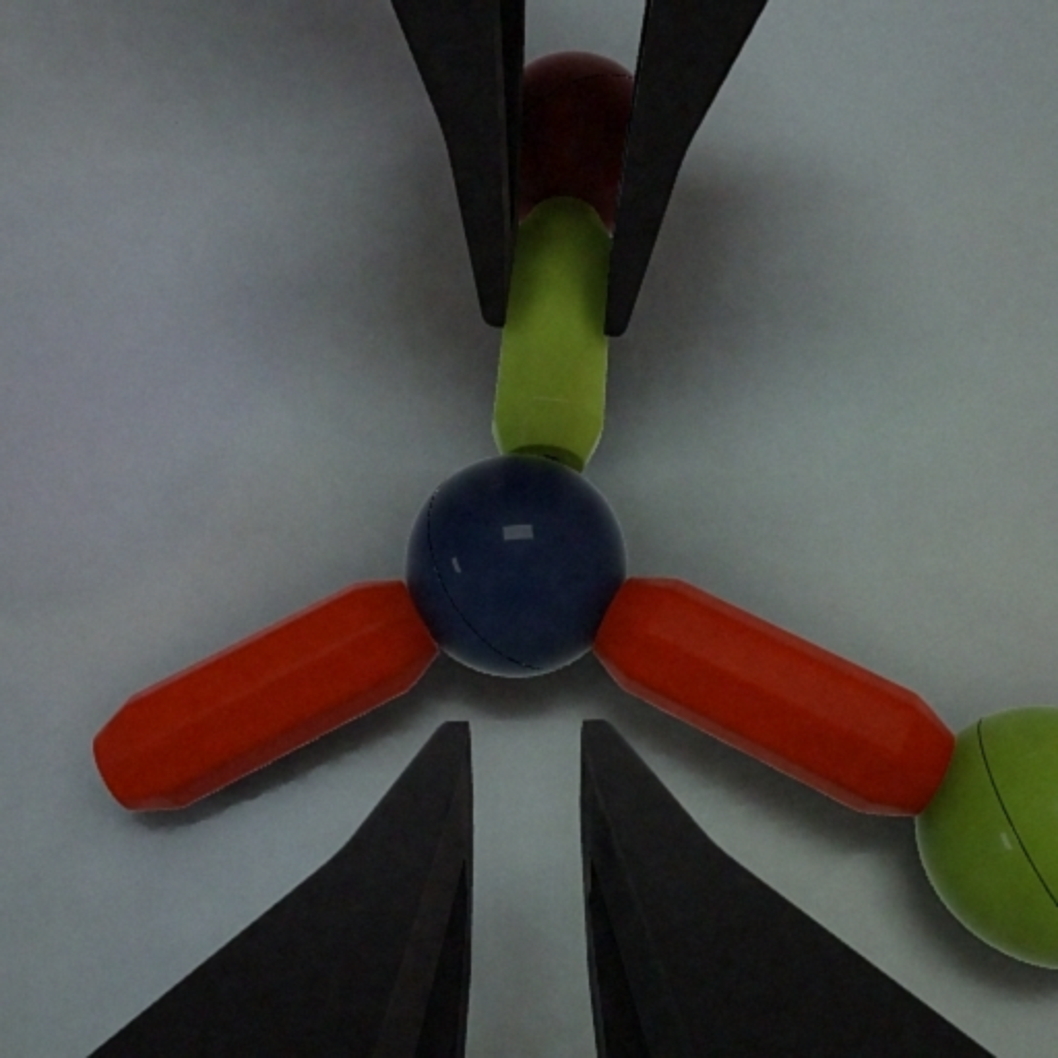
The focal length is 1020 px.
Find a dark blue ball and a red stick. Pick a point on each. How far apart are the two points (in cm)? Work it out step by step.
Dark blue ball: pixel (548, 577), depth ≈ 14.2 cm
Red stick: pixel (908, 744), depth ≈ 13.6 cm
Offset in the image plane ≈ 5.3 cm
Depth offset = 14.2 - 13.6 = 0.6 cm
Straight-line distance = √(offset in the image plane² + depth offset²) = √(5.3² + 0.6²) = 5.3 cm
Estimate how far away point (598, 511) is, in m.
0.150
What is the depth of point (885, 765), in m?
0.136
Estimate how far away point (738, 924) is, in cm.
6.5
